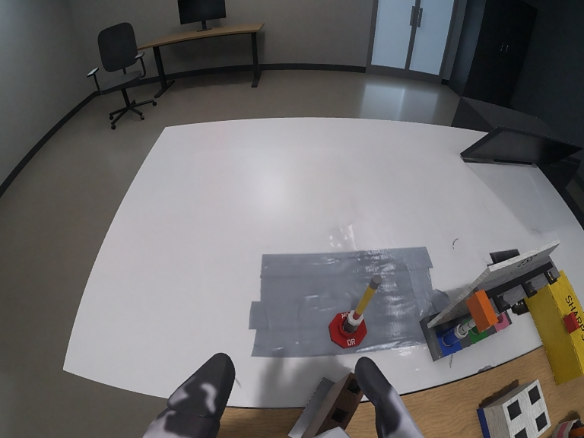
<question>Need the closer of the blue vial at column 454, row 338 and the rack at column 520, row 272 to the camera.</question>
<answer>the rack</answer>
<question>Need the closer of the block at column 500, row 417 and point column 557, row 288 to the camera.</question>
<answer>the block at column 500, row 417</answer>
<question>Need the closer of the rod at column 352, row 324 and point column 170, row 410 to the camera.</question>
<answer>point column 170, row 410</answer>
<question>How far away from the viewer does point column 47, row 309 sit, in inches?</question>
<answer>41.5in</answer>
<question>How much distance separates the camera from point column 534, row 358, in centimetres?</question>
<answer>30.6cm</answer>
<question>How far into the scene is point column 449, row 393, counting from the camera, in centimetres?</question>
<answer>30.1cm</answer>
